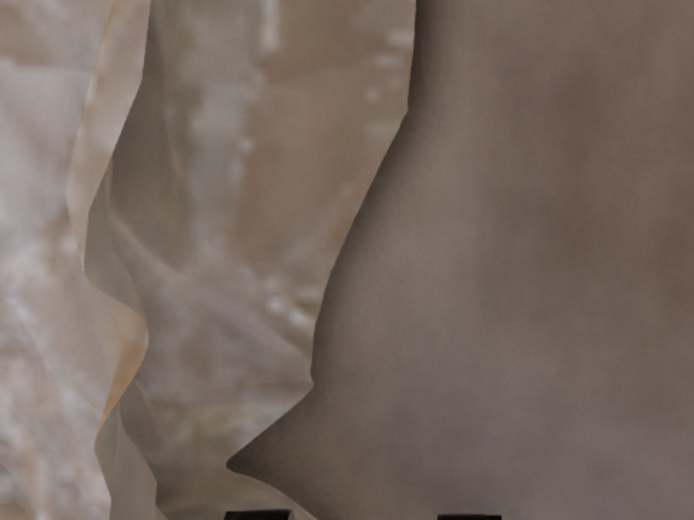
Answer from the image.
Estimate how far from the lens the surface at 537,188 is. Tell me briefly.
About 9.3 cm from the camera.
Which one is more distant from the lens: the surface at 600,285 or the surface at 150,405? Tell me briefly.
The surface at 150,405 is further away.
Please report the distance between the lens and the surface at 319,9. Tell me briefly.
Looks like 8.1 cm.
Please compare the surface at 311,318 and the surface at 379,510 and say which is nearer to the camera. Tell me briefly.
The closer one is the surface at 311,318.
